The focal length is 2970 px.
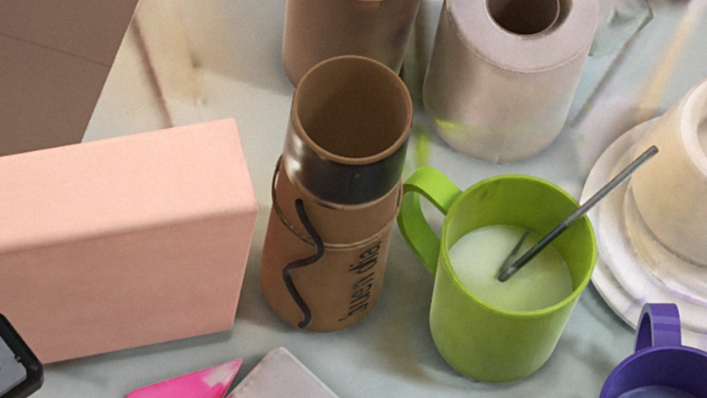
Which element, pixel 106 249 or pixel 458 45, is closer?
pixel 106 249

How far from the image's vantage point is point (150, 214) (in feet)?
4.94

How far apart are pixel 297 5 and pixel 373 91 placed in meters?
0.13

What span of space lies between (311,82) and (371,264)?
131 millimetres

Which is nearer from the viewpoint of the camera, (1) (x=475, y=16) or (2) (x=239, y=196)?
(2) (x=239, y=196)

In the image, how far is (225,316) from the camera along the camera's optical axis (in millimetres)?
1635

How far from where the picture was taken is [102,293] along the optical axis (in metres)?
1.56

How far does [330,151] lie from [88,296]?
155 millimetres

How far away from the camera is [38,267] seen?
1.51m

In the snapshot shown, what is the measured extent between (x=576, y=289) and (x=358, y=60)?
0.20 meters

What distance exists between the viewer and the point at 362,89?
1.54m

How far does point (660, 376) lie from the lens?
160.4cm

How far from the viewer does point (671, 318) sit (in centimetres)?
159.1

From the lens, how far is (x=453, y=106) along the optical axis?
1.69m

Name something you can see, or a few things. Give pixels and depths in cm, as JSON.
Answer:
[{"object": "brown cup", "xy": [360, 157], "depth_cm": 160.6}, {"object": "pale pink box", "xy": [48, 239], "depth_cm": 149.5}]

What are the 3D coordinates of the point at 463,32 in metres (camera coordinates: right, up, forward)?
(0.061, 0.092, 1.631)

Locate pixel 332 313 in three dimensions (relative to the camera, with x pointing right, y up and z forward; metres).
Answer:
(-0.012, -0.063, 1.638)

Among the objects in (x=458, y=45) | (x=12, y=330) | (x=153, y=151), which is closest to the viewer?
(x=12, y=330)
